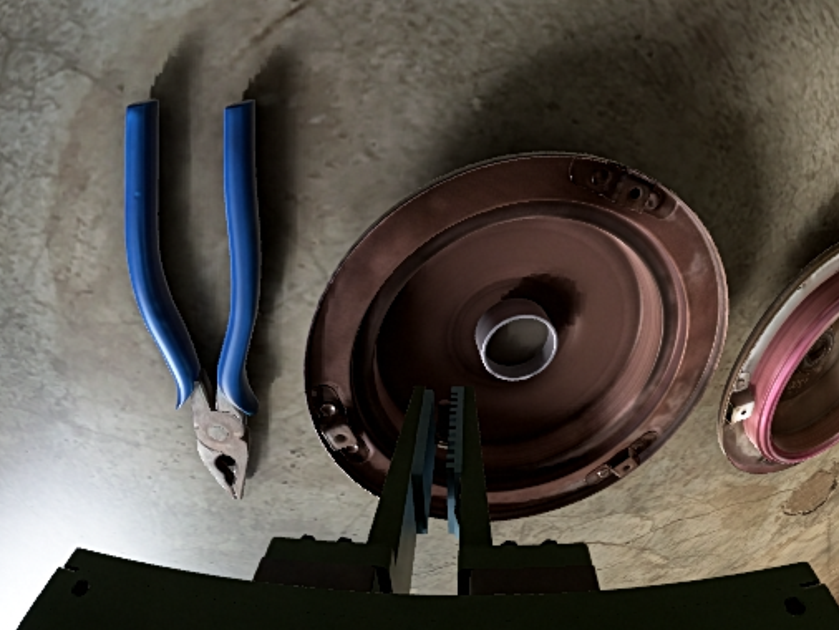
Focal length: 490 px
**The motor cover at (836, 327) left of the gripper? True or false?**
False.

**I need to know whether the blue handled pliers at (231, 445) is less than 31 centimeters from the hand's fingertips. True or false?**
True.

**Along the gripper's forward direction, how far do the fingertips have left to the motor cover at (836, 327)? Give it in centimetres.**
12.7 centimeters.

